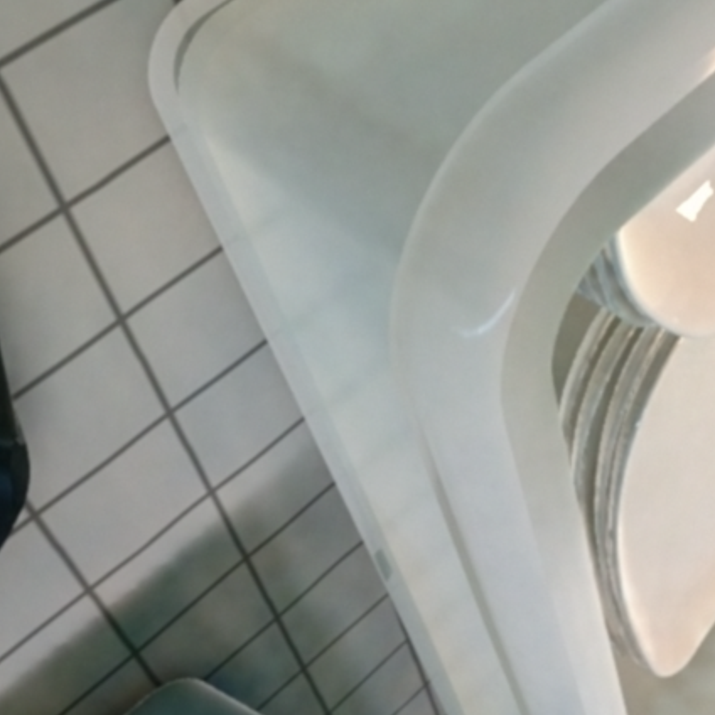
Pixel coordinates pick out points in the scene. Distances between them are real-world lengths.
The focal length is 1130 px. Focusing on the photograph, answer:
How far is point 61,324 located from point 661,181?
0.178 m

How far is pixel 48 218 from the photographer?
0.280 m

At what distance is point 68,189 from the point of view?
0.918 ft

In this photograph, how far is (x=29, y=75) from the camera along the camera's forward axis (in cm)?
25.9

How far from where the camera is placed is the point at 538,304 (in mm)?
164

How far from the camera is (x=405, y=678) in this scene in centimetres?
51.2

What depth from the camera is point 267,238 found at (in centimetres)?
27.7

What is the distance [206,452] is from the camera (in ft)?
1.170

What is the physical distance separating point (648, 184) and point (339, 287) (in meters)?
0.096

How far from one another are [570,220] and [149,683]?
0.285 m

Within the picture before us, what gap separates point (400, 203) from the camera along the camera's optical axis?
0.208 meters

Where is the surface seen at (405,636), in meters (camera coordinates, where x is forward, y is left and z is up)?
(0.495, -0.021, -0.121)

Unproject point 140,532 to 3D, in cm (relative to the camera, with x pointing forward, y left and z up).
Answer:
(35.4, 6.7, -5.4)

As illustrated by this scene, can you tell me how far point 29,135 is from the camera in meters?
0.266

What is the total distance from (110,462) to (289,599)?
0.388ft

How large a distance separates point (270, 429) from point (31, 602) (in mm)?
90

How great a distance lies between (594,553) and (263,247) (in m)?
0.287

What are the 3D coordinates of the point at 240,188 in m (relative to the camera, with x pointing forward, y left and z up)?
(0.269, 0.028, 0.040)
